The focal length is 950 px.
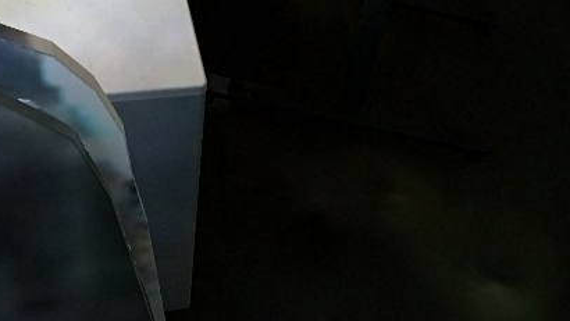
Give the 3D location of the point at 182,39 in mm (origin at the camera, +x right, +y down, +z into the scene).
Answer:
(-198, -236, 1859)

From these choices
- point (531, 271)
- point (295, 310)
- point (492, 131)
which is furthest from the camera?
point (492, 131)

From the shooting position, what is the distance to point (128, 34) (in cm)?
185.2

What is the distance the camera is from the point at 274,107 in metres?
2.92

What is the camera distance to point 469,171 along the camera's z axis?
2979mm

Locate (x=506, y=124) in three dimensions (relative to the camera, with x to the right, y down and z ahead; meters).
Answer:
(0.741, -0.121, 3.121)

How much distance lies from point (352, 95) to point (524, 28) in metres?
0.89

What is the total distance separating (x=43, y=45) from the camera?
1.15m

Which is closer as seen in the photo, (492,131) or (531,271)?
(531,271)

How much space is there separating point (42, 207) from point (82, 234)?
9.9 centimetres

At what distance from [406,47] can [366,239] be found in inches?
32.18

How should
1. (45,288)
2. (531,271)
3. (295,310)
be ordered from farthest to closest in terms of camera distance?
1. (531,271)
2. (295,310)
3. (45,288)

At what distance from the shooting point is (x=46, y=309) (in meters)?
1.58

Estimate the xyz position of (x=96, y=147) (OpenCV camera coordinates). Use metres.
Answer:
(-0.256, -0.017, 1.310)

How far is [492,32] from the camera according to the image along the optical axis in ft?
11.08

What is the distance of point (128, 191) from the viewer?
1.41 m

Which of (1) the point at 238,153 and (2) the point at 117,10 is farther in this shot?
(1) the point at 238,153

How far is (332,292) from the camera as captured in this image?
104.51 inches

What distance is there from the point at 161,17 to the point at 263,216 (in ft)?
3.31

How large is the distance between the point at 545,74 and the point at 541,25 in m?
0.24

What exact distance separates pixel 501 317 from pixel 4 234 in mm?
1689

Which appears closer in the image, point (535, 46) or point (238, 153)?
point (238, 153)

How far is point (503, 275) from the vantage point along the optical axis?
2.76 metres
